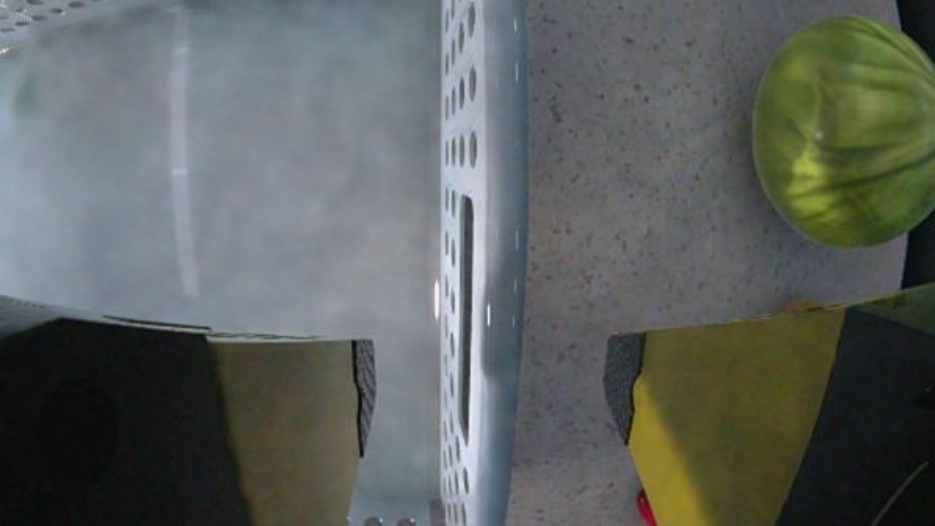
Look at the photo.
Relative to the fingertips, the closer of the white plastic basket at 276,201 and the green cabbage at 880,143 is the white plastic basket.
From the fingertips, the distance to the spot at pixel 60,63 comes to 23.7 cm.
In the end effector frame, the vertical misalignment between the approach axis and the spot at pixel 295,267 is 0.4 cm up.
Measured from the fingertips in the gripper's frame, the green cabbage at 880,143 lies 13.2 cm right, 5.4 cm up and 0.6 cm forward.
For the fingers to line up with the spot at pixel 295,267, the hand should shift 6.9 cm left.
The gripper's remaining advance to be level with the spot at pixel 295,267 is 7.7 cm.
